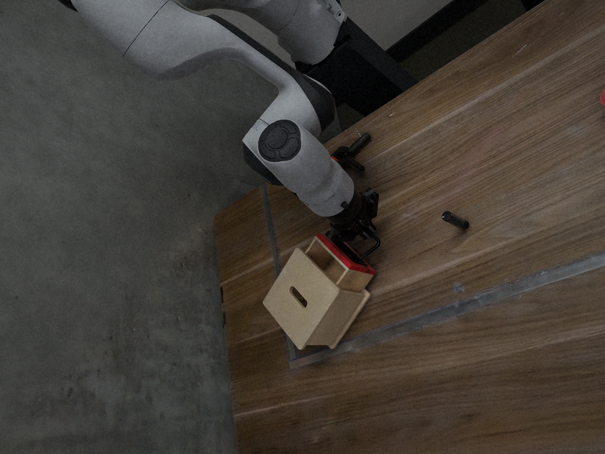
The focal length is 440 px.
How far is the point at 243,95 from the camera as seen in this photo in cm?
170.3

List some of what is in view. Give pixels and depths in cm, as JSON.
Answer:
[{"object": "light wooden box", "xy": [314, 308], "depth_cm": 86.6}, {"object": "black spring clamp", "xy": [348, 156], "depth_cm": 99.9}]

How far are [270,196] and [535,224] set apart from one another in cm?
65.4

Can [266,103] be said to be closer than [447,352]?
No

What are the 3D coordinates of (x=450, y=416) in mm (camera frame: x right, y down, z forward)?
(255, 327, 764)

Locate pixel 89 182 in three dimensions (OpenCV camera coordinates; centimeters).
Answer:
(-51.4, -10.7, 107.2)

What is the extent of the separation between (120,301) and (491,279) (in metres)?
0.79

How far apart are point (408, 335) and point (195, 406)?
0.55m

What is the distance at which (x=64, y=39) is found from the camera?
1.18 m

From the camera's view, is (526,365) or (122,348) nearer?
(526,365)

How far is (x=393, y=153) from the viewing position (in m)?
0.95

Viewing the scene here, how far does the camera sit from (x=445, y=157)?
86.8 cm

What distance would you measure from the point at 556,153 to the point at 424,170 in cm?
23.5

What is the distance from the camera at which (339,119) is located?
2.29 m

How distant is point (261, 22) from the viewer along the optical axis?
3.416 feet

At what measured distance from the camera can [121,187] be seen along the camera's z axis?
1.13 meters

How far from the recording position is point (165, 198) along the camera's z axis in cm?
122.8

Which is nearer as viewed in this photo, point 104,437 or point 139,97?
point 104,437
